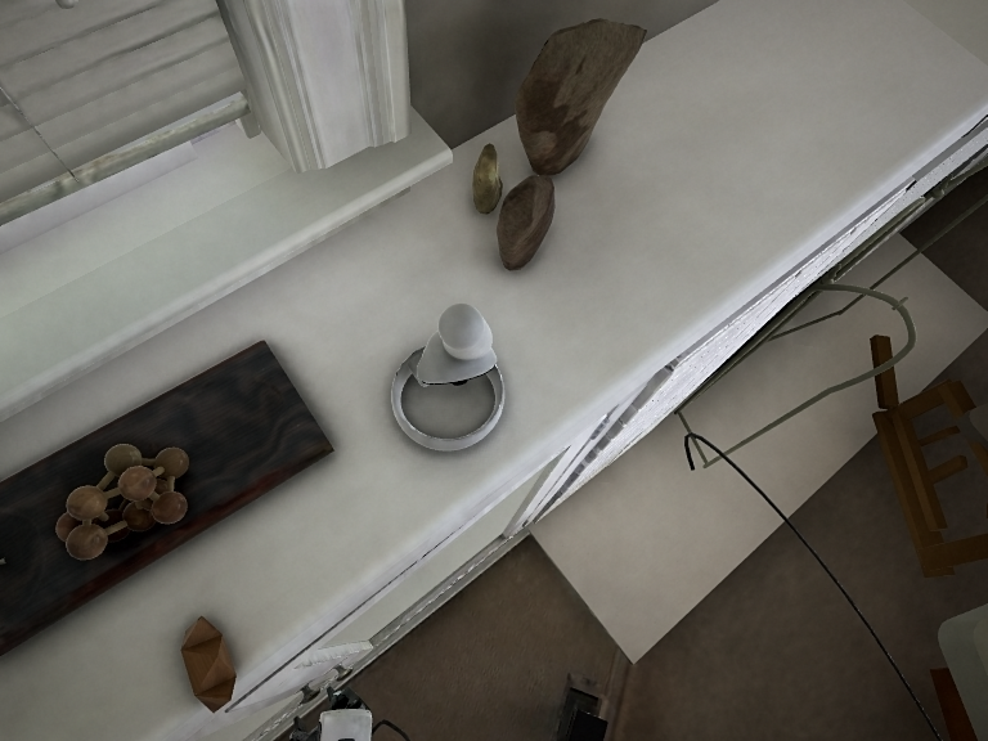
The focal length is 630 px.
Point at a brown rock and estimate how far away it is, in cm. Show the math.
Position in the image: (526, 219)
Opposite edges: (512, 269), (536, 174)
Size in the image = sqrt((536 - 512)**2 + (269 - 174)**2) = 98 px
Physical size ~ 8.8 cm
Distance = focal length * physical size / size in the image = 630 * 8.8 / 98 = 56.6 cm
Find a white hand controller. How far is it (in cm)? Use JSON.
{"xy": [470, 349], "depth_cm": 43.9}
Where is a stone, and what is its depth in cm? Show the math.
Position in the image: (488, 158)
Opposite edges: (487, 144), (487, 213)
Size in the image = 213 - 144 = 69 px
Physical size ~ 6.4 cm
Distance = focal length * physical size / size in the image = 630 * 6.4 / 69 = 58.4 cm
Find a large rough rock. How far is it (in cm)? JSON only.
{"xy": [571, 75], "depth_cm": 50.9}
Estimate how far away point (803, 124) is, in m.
0.687
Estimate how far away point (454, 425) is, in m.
0.528
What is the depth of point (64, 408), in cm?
50.7
